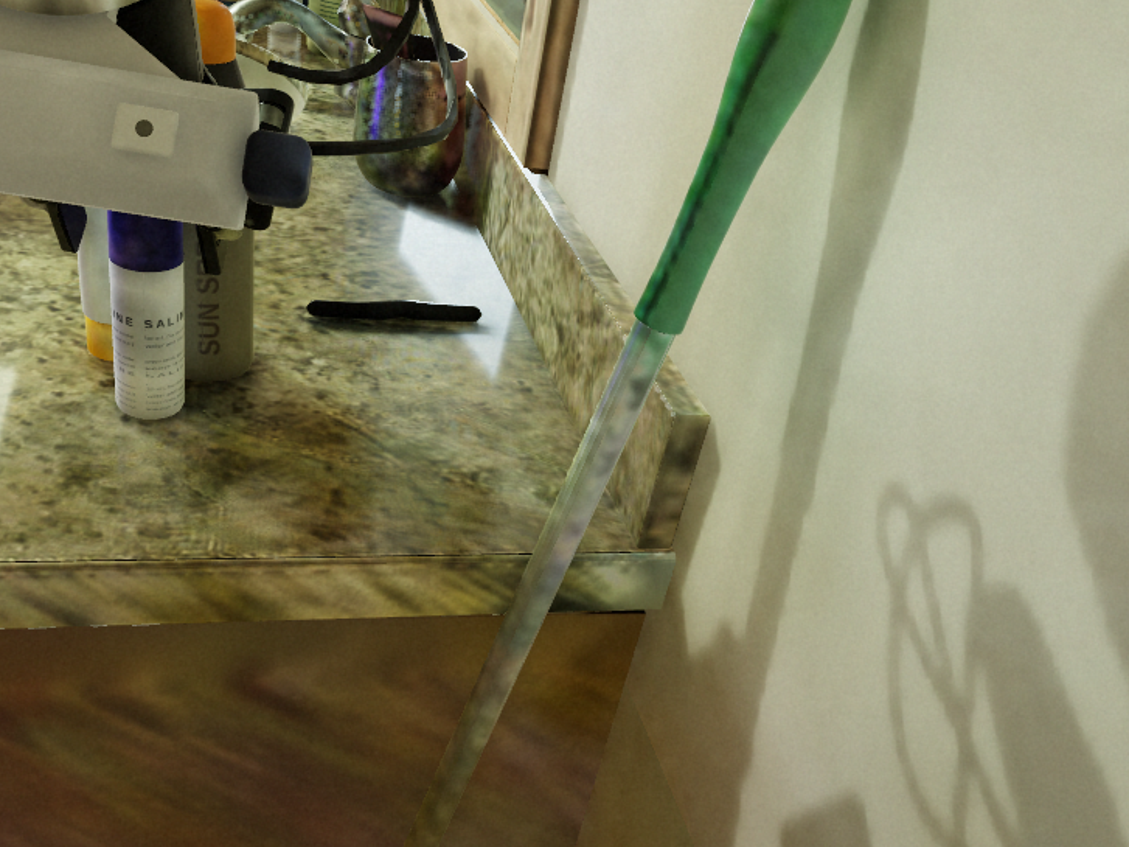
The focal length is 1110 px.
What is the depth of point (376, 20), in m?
0.812
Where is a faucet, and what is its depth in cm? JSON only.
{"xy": [347, 55], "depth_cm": 106.3}
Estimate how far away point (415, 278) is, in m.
0.771
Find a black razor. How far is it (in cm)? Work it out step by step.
Location: (340, 311)
Endpoints: (306, 307), (481, 312)
Apparent size = sqrt((481 - 306)**2 + (312 - 307)**2) = 175 px
Actual size ~ 11.2 cm
Depth = focal length * actual size / apparent size = 1110 * 11.2 / 175 = 71.0 cm
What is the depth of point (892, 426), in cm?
38.2
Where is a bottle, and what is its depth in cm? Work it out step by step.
Location: (135, 365)
Endpoints: (113, 340), (184, 338)
Apparent size = sqrt((184 - 113)**2 + (340 - 338)**2) = 71 px
Actual size ~ 3.4 cm
Depth = focal length * actual size / apparent size = 1110 * 3.4 / 71 = 53.2 cm
